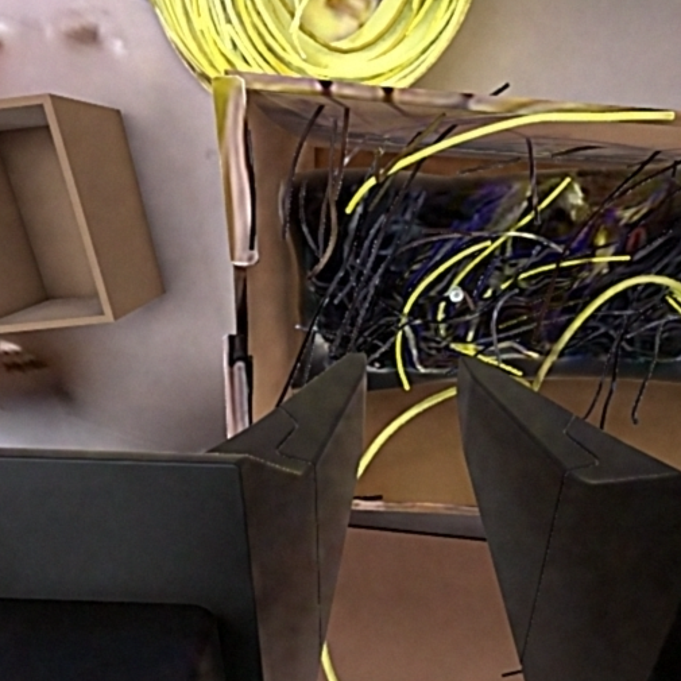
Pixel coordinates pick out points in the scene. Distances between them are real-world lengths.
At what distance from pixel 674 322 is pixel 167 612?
39.8 cm

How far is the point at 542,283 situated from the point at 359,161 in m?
0.211

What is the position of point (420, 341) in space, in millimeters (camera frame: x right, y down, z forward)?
(59, -1, 333)

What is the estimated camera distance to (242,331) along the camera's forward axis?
24.4cm

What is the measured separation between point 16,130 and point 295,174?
0.307 m

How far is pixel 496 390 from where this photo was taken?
84 millimetres

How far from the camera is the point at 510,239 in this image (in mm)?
298

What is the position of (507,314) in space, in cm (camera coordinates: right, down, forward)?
(12.2, -2.0, 33.2)

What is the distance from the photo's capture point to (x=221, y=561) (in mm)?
41

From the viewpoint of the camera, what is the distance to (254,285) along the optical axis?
252 mm

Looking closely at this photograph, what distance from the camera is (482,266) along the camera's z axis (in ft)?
1.020

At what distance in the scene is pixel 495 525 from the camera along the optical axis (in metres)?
0.082

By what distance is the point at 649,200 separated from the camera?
303mm

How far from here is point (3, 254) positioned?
0.455 meters

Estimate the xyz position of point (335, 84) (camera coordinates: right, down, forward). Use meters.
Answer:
(0.000, -0.108, 0.199)

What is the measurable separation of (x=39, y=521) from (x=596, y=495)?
52 mm
